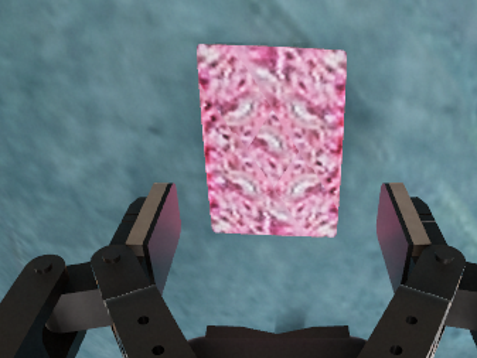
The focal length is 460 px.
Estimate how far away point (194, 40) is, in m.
0.170
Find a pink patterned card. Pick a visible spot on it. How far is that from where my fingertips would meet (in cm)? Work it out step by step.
Where the fingertips would meet: pixel (278, 205), depth ≈ 15.8 cm
Pink patterned card: pixel (265, 108), depth ≈ 18.1 cm
Ahead = object depth − fingertip depth = 18.1 − 15.8 = 2.3 cm
Right of the fingertips ≈ -0.5 cm
Down from the fingertips ≈ -3.5 cm
Distance = √(ahead² + right² + down²) = √(2.3² + (-0.5)² + (-3.5)²) = 4.2 cm
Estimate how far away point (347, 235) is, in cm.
21.1
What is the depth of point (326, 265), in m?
0.219
